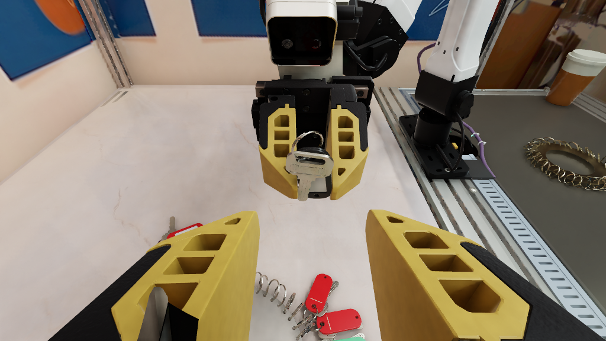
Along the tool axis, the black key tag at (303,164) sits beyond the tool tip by 46 millimeters.
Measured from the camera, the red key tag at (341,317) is 291 millimeters away.
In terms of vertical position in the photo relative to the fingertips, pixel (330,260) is further down.
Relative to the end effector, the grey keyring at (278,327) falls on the left.
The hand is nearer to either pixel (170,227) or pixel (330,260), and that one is pixel (330,260).
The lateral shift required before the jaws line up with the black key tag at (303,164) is 4 millimeters left.
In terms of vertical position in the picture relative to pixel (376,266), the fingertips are further up.
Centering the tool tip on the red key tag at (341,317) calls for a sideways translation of 39 millimeters right.
